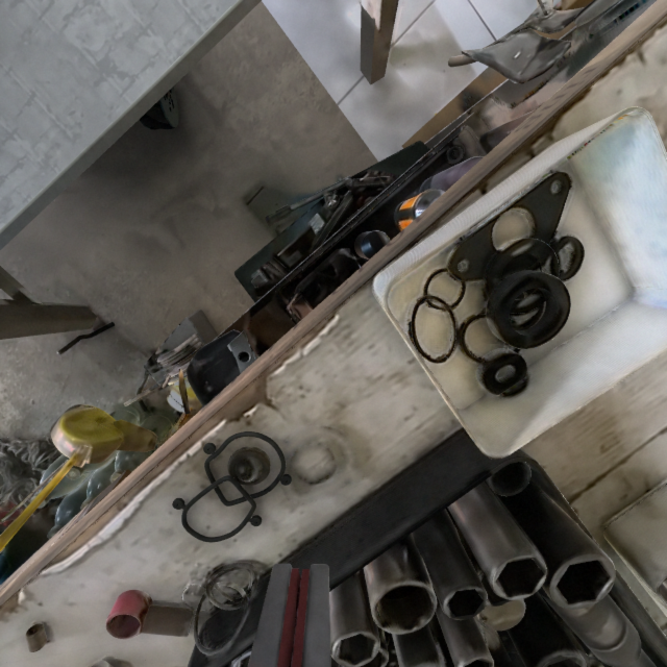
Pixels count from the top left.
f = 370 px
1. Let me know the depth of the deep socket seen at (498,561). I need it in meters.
0.150 m
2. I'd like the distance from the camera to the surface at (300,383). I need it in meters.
0.182 m
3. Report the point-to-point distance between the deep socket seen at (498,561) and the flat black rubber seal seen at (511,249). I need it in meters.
0.132 m
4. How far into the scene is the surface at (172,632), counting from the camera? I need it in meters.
0.197 m
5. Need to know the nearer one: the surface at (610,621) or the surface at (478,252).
The surface at (478,252)
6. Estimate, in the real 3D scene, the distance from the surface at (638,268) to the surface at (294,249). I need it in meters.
0.595 m
